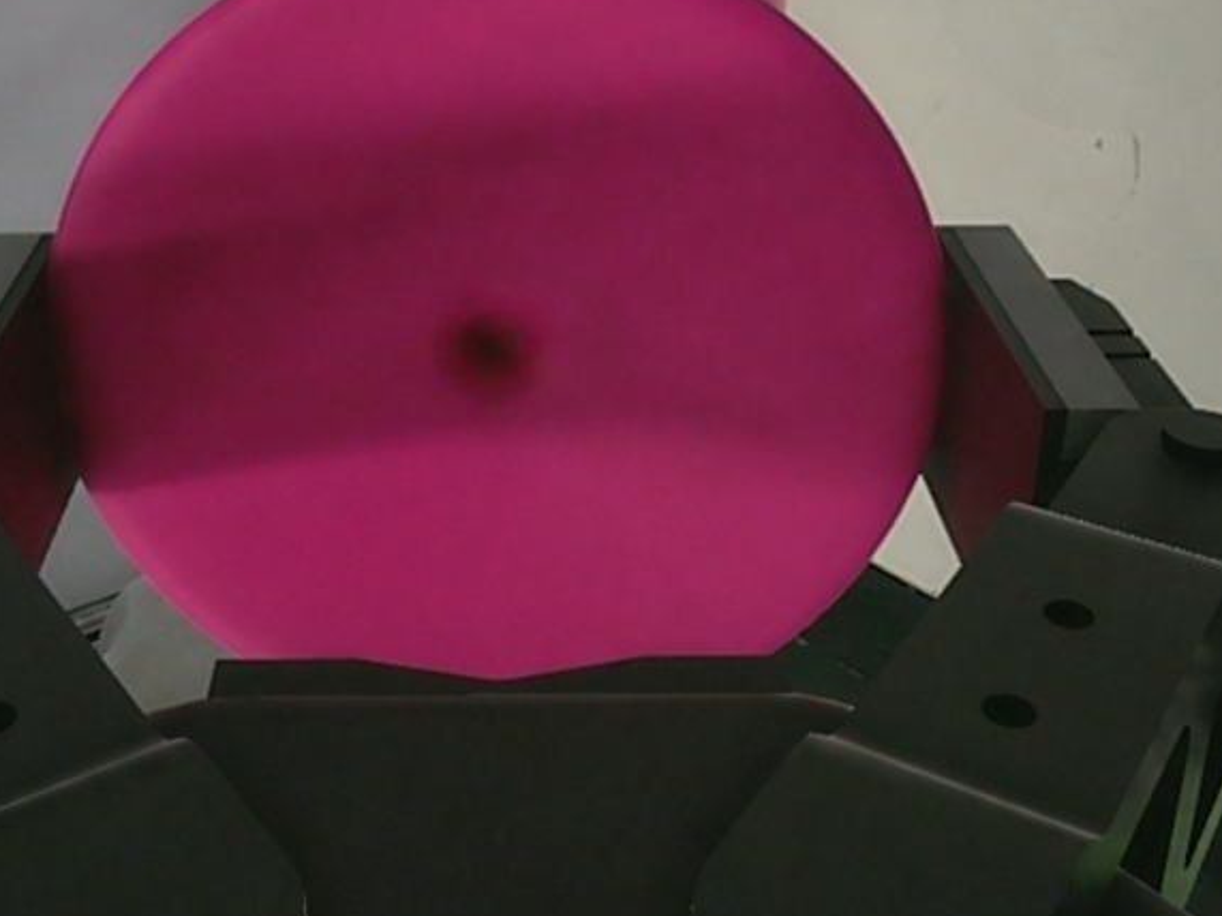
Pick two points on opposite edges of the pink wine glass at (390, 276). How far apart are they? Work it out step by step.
Real size: about 7.2 cm
Endpoints: (64, 434), (838, 61)
Apparent size = sqrt((838 - 64)^2 + (434 - 61)^2) = 859 px
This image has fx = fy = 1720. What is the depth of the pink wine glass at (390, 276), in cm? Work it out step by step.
Depth = focal length * real size / apparent size = 1720 * 7.2 / 859 = 14.4 cm
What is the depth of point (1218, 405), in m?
0.682
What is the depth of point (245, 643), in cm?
15.6
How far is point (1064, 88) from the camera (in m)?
0.704
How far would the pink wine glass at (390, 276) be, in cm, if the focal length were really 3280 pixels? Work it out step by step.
Depth = focal length * real size / apparent size = 3280 * 7.2 / 859 = 27.5 cm
